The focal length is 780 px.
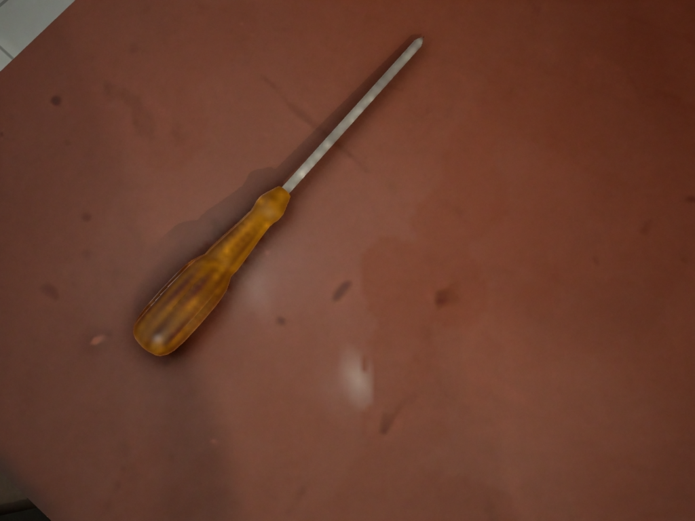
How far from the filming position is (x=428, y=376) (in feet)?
1.228

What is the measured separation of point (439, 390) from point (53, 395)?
183 mm

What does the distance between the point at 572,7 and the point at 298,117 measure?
164 mm

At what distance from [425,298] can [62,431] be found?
0.184 meters

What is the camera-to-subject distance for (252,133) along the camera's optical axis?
409 mm

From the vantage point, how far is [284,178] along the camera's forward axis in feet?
1.320

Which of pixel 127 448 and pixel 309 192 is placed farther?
pixel 309 192

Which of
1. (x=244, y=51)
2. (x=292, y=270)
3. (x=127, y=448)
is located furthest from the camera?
(x=244, y=51)

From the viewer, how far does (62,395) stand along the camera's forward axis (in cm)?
37.2

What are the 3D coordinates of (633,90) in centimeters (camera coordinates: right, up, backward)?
(15.2, 9.1, -41.6)

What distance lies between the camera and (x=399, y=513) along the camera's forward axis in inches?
14.06

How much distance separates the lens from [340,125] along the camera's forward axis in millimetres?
401

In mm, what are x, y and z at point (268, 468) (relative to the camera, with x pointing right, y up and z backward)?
(-37, -96, -363)

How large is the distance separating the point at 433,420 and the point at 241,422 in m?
0.091

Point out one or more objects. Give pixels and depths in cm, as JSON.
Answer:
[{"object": "yellow handled screwdriver", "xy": [180, 292], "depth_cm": 36.1}]

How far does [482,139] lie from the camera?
0.408 m

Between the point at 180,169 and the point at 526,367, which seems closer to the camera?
the point at 526,367

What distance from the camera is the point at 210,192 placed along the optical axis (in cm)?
40.0
